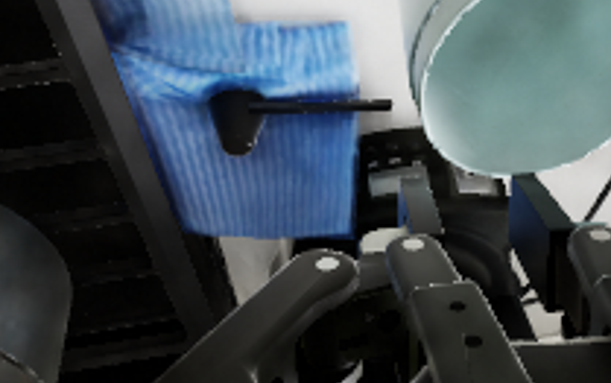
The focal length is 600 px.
<question>Who is nearer to the camera, the point at (106, 217) or the pale teal cup at (571, 13)?</question>
<answer>Of the point at (106, 217) and the pale teal cup at (571, 13), the lower depth value goes to the pale teal cup at (571, 13).</answer>
<question>how much further back is the black scoop at (229, 106) compared to the point at (463, 27)</question>
<answer>Subtracting the depth of the point at (463, 27) from that of the black scoop at (229, 106) gives 6.4 centimetres.</answer>
<question>Of the point at (203, 317) and the point at (10, 13), which is a longer way from the camera?</question>
<answer>Given the point at (203, 317) and the point at (10, 13), the farther one from the lens is the point at (203, 317).</answer>
<question>Can you estimate how far the point at (203, 317) is from the black scoop at (229, 106)?</question>
<answer>A straight line from the black scoop at (229, 106) to the point at (203, 317) would be 17.9 centimetres long.</answer>
<question>What is the distance between the pale teal cup at (571, 13) and the point at (127, 141), measured point to point?</question>
<answer>Going straight from the pale teal cup at (571, 13) to the point at (127, 141) covers 23.2 centimetres.</answer>
<question>Guess how far the point at (191, 127) is from the lens.</question>
<answer>The distance from the camera to the point at (191, 127) comes out to 36.3 centimetres.</answer>
